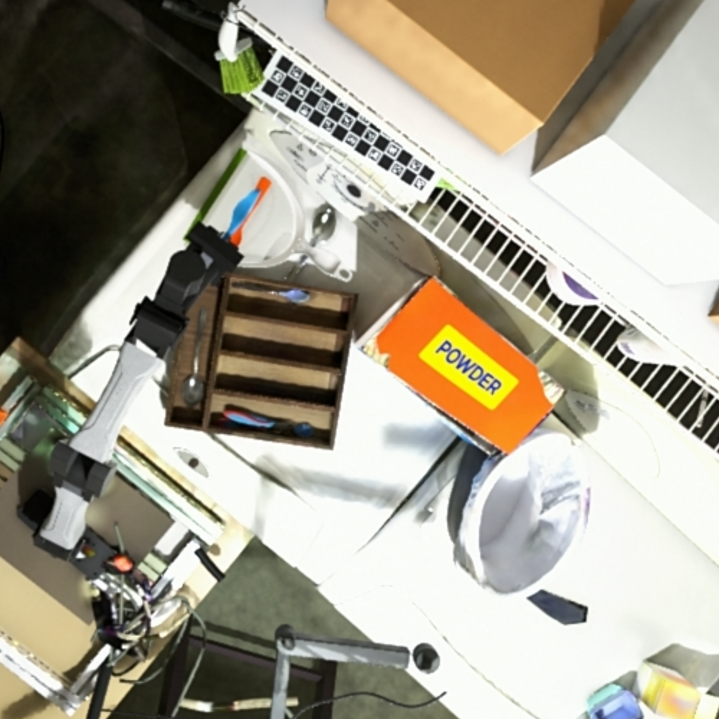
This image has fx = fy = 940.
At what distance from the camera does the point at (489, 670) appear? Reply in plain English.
From the lens, the point at (489, 670) is about 1.81 m away.
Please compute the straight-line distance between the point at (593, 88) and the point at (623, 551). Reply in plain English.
The point at (593, 88) and the point at (623, 551) sit about 1.02 m from each other.
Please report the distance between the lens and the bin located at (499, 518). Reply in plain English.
The bin located at (499, 518) sits 1.75 m from the camera.
